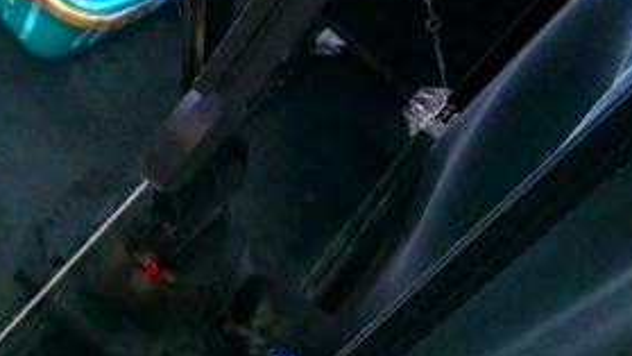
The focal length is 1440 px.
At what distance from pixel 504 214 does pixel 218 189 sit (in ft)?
1.880

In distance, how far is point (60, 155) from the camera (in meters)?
1.372

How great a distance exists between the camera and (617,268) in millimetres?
653

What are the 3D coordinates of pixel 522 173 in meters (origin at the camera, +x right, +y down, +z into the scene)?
(0.170, -0.004, 1.209)

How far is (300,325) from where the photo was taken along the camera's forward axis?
128.9 cm

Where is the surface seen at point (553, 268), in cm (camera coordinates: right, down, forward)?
(11.4, 4.3, 70.1)

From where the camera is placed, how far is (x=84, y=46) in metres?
1.459

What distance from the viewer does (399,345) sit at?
2.347ft

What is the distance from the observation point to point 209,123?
0.530 meters

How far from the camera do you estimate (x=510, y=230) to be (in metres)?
0.647

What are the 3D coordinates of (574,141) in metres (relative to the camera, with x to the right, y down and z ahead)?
(0.108, -0.015, 0.612)

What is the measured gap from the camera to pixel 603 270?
66.3 centimetres

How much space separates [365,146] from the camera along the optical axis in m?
1.573
